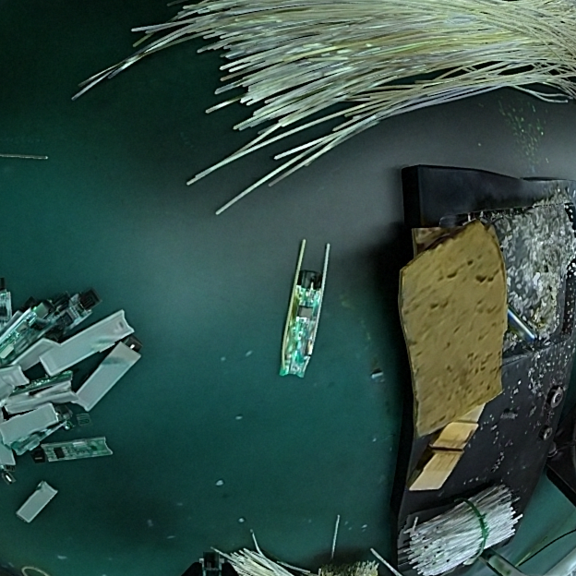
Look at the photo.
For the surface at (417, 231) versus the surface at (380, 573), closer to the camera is the surface at (417, 231).
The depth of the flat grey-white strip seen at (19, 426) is 9.5 centimeters.
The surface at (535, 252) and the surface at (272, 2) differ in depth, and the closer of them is the surface at (272, 2).
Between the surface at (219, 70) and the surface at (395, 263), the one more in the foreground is the surface at (219, 70).
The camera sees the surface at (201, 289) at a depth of 10.8 centimeters.
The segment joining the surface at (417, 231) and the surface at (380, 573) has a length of 19.8 centimeters.
